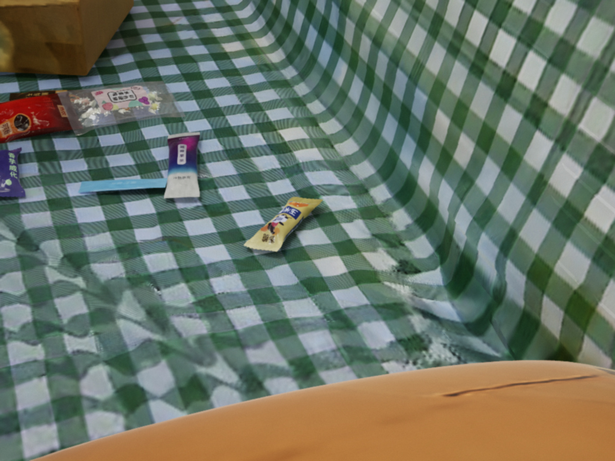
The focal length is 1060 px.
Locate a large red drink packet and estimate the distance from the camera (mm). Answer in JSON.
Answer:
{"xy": [53, 119], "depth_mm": 1325}

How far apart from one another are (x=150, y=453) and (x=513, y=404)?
22.4 centimetres

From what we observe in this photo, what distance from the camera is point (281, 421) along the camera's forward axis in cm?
65.9

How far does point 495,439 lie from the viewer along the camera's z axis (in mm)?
589

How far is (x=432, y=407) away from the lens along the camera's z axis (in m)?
0.645

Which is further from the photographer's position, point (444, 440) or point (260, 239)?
point (260, 239)

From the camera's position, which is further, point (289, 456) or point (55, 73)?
point (55, 73)

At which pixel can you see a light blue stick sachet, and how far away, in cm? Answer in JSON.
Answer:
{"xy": [161, 183], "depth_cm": 120.6}

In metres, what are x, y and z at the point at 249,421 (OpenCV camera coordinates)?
(-0.037, 0.121, 0.671)

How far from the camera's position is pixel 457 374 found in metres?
0.723

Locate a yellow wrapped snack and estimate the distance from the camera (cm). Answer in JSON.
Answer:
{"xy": [276, 233], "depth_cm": 111.0}

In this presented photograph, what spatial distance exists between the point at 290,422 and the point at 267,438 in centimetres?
2.5

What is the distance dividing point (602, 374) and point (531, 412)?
4.91 inches

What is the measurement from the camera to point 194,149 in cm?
127.1

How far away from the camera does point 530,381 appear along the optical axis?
2.269ft

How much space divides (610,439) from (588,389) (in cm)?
9.2

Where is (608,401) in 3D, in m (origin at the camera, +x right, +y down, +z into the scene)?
(0.182, 0.104, 0.643)

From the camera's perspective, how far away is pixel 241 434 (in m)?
0.648

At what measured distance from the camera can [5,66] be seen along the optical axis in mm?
1445

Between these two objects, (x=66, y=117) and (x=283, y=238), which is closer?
(x=283, y=238)
